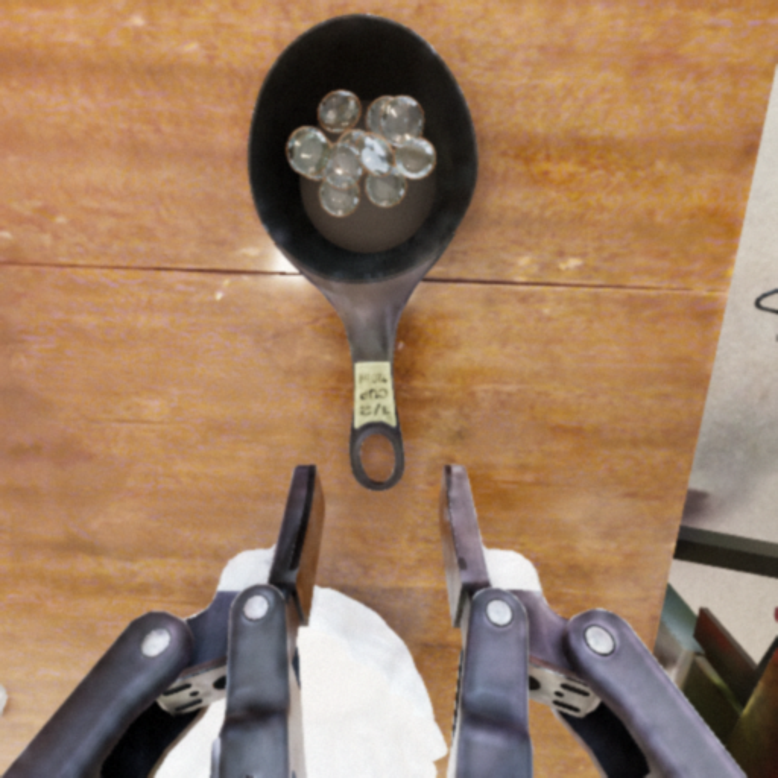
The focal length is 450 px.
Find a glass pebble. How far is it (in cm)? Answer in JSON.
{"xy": [344, 177], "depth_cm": 18.2}
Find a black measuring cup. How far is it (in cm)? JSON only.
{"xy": [366, 60], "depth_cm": 16.6}
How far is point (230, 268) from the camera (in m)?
0.21
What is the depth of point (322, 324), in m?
0.21
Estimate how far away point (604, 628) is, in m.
0.09
